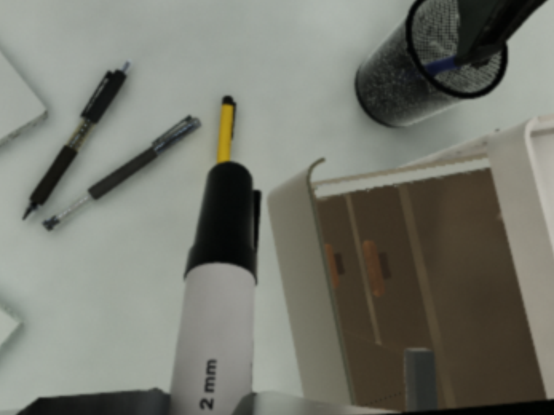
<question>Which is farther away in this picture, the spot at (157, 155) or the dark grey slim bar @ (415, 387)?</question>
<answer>The spot at (157, 155).</answer>
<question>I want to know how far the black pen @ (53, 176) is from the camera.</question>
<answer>0.303 m.</answer>
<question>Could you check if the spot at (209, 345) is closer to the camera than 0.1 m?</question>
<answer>Yep.</answer>
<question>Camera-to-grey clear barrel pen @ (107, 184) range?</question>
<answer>0.314 m.</answer>
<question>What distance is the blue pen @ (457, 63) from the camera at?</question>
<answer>0.298 m.</answer>
